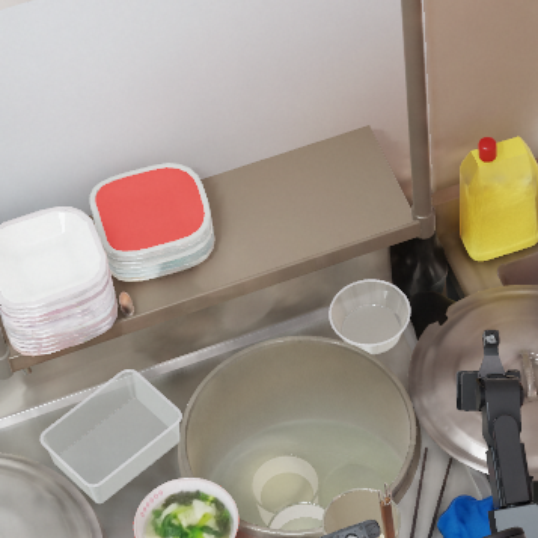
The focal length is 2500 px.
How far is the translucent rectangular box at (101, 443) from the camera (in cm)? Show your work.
Actual size ≈ 22.1 cm
Edges: (64, 473), (164, 395)
Apparent size = √((164 - 64)² + (473 - 395)²) = 127 px
Depth = focal length · actual size / apparent size = 2500 · 22.1 / 127 = 435.0 cm
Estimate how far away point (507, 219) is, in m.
4.602
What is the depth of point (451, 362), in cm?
450.8
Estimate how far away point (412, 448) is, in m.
4.405
